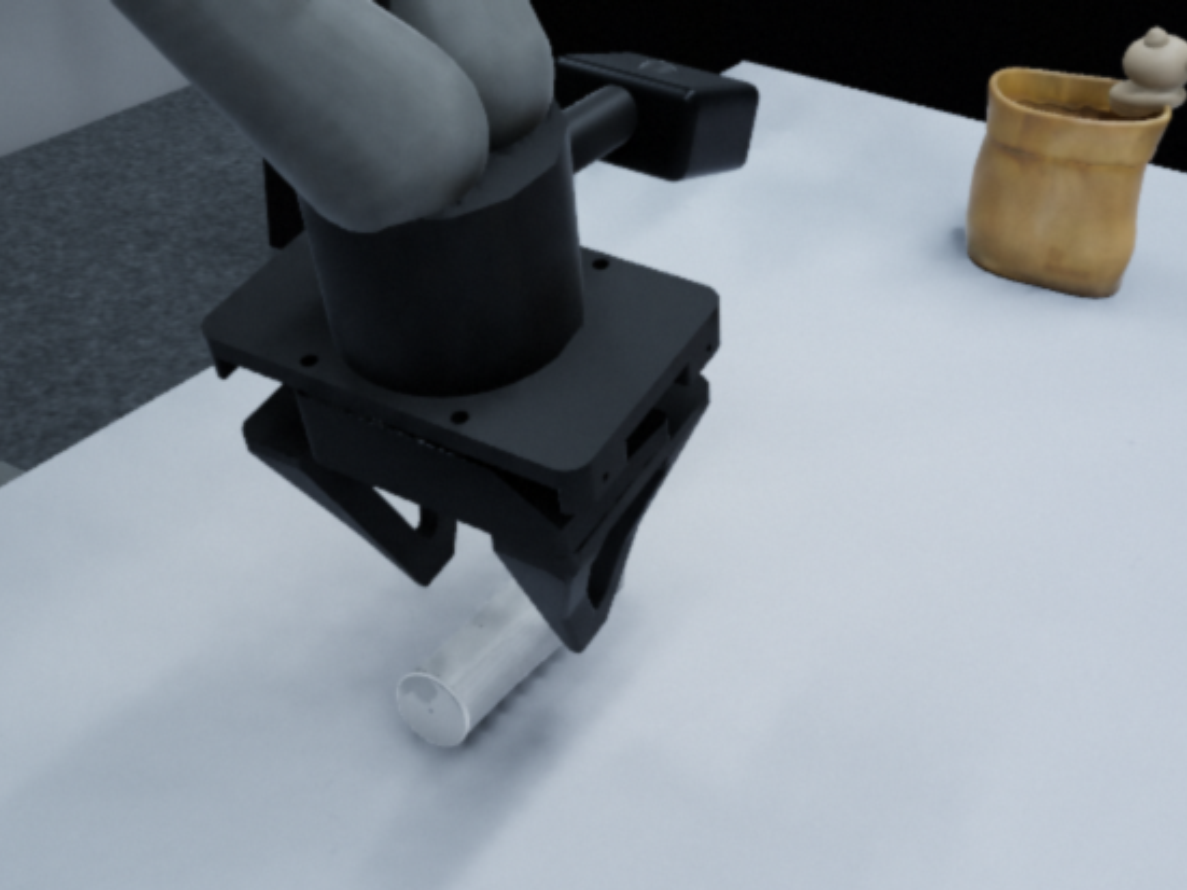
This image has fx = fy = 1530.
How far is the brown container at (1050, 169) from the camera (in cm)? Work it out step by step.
Actual size ≈ 7.0 cm
Edge pixels: (986, 115), (1143, 178)
Size in the image = sqrt((1143 - 986)^2 + (178 - 115)^2) = 169 px
Distance = focal length * actual size / size in the image = 1530 * 7.0 / 169 = 63.4 cm
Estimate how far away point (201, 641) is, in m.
0.435
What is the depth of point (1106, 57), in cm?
177.4
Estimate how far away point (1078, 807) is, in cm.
40.2
